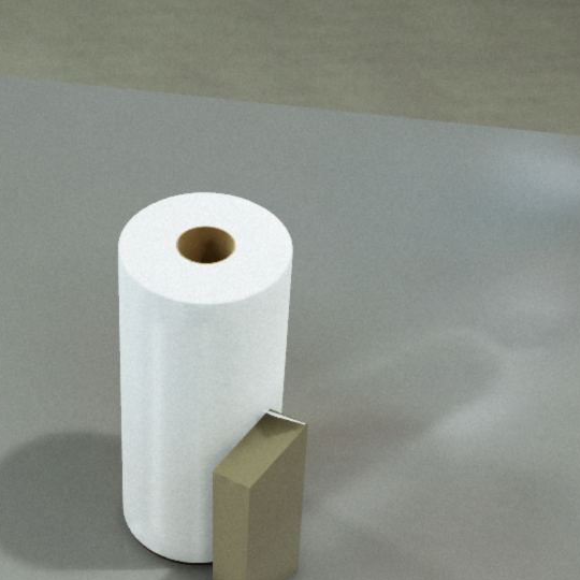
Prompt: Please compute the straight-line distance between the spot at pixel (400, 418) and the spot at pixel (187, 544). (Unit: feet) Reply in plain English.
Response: In the real scene, the spot at pixel (400, 418) and the spot at pixel (187, 544) are separated by 0.8 feet, point to point.

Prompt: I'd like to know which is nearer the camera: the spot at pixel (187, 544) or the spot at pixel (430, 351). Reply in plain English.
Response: Of the spot at pixel (187, 544) and the spot at pixel (430, 351), the camera is closer to the spot at pixel (187, 544).

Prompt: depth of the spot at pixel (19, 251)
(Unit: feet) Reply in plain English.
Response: As far as I can tell, the spot at pixel (19, 251) is 5.2 feet from the camera.

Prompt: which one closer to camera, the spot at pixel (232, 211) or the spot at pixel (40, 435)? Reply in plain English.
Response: The spot at pixel (232, 211) and the spot at pixel (40, 435) differ in depth, and the closer of them is the spot at pixel (232, 211).

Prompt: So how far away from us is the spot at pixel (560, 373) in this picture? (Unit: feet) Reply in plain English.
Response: The camera depth at the spot at pixel (560, 373) is 4.9 feet.

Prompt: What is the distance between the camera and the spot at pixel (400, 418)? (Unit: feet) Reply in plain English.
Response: The depth of the spot at pixel (400, 418) is 4.8 feet.

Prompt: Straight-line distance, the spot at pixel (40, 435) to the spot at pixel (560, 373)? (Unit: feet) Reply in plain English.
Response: From the spot at pixel (40, 435) to the spot at pixel (560, 373) it is 1.5 feet.

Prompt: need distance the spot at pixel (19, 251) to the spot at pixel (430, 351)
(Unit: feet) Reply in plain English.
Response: Straight-line distance, the spot at pixel (19, 251) to the spot at pixel (430, 351): 1.3 feet.

